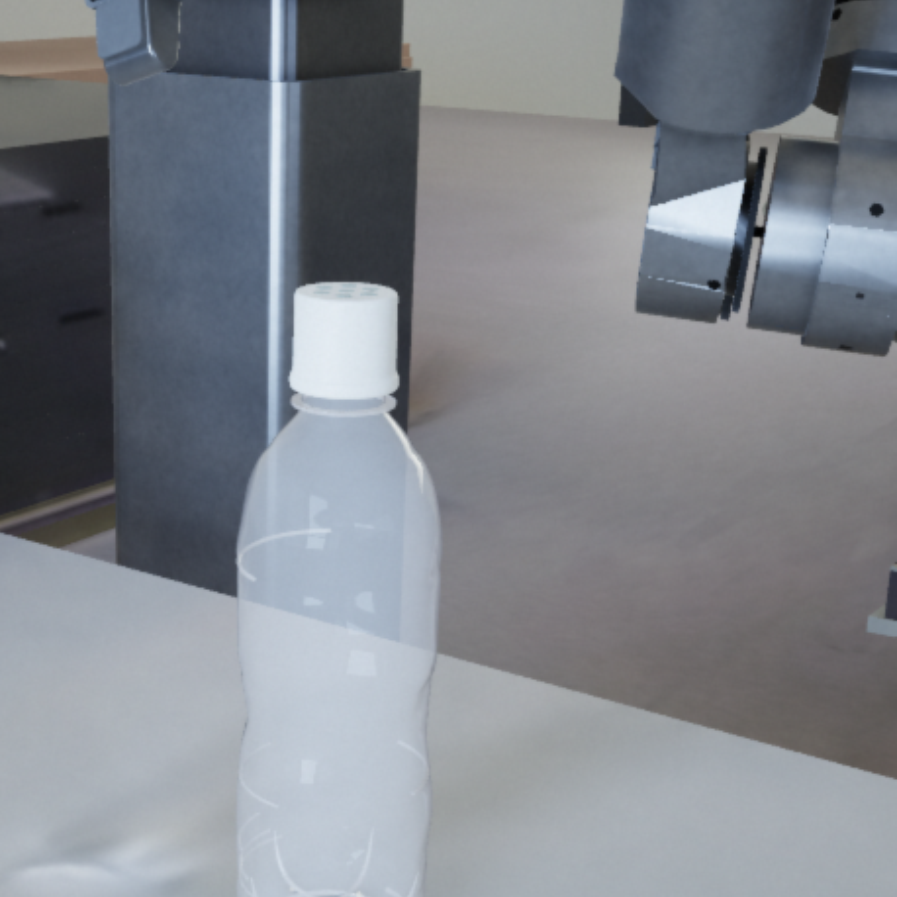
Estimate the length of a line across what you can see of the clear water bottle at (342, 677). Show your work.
Actual size ≈ 5.8 cm
Endpoints: (241, 677), (430, 677)
Apparent size = 430 - 241 = 189 px
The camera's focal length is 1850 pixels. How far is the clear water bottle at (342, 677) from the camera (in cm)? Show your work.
Distance = focal length × actual size / apparent size = 1850 × 5.8 / 189 = 56.8 cm
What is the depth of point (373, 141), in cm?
106.7
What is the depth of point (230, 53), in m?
1.024
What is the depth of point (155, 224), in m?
1.077
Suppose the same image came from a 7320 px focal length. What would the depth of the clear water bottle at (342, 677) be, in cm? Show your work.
Distance = focal length × actual size / apparent size = 7320 × 5.8 / 189 = 224.6 cm
